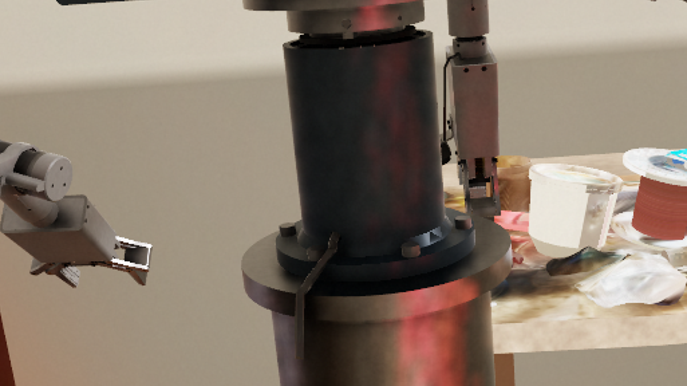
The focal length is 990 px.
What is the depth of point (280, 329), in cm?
57.8
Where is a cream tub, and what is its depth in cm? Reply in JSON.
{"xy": [573, 217], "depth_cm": 121.2}
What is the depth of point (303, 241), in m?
0.578
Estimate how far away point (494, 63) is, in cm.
93.4
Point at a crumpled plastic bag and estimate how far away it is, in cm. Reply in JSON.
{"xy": [620, 276], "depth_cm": 103.6}
